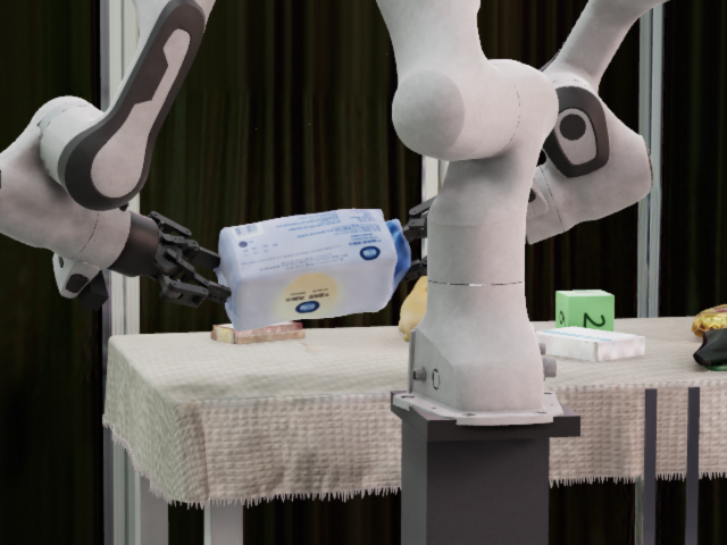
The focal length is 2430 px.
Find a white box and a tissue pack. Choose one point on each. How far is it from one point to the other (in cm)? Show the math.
White box: at (569, 342), depth ≈ 321.4 cm
Tissue pack: at (309, 250), depth ≈ 296.4 cm
Gap across the image ≈ 35.9 cm
Depth gap = 321.4 - 296.4 = 25.0 cm
Total distance = √(gap across the image² + depth gap²) = √(35.9² + 25.0²) = 43.7 cm
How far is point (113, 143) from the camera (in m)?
2.71
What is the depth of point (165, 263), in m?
2.91
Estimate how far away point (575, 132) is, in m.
2.95
